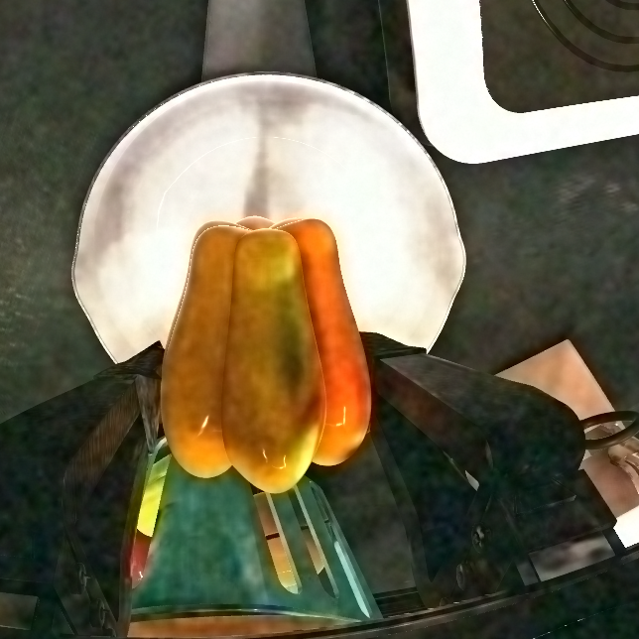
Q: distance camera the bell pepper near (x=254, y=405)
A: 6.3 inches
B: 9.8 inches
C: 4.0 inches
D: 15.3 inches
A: C
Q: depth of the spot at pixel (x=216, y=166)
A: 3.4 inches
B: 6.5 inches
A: B
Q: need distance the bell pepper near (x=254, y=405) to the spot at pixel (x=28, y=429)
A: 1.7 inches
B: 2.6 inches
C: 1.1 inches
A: A
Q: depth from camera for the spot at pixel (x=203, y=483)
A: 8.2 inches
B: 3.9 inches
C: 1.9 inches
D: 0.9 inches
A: A
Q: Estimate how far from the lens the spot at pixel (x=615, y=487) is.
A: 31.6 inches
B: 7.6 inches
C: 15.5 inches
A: B
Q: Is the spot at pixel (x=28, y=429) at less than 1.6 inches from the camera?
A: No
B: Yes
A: A
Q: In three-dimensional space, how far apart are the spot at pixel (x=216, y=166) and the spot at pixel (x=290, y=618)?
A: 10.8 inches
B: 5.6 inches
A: B
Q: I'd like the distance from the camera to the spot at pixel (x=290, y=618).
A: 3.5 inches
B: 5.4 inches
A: B
